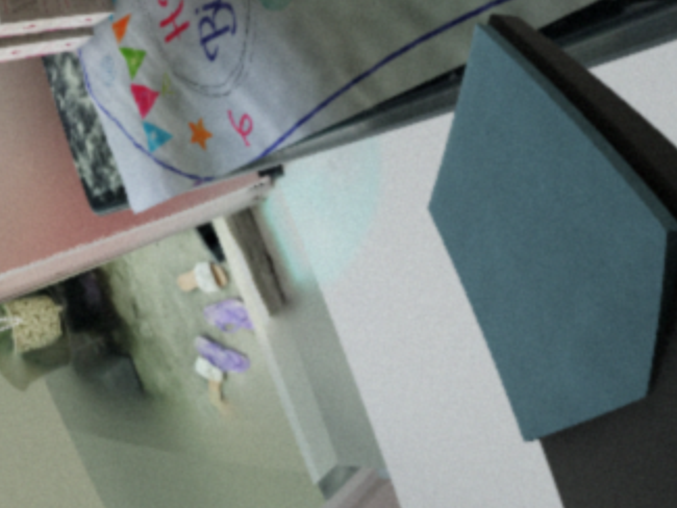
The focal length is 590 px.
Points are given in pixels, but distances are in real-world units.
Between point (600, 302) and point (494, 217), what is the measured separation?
2.1 centimetres

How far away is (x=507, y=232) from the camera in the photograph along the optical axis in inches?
2.46

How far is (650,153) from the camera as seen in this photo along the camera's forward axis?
45 mm

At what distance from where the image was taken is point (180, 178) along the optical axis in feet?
2.546

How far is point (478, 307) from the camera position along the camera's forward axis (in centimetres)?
6.9

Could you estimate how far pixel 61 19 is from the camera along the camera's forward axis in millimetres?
678

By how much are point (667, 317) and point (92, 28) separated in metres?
0.905

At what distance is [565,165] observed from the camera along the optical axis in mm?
51

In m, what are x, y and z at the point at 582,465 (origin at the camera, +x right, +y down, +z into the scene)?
(0.024, 0.020, 0.051)

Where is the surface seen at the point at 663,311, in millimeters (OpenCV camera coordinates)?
(25, 5, 41)

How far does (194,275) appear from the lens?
5.663 feet

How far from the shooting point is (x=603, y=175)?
0.046 meters

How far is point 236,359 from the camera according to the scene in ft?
5.872

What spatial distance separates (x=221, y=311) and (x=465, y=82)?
173.0cm

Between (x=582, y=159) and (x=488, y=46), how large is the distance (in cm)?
2.2

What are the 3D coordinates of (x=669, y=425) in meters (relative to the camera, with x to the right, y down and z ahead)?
(0.026, 0.014, 0.041)

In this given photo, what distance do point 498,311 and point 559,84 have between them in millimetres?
25
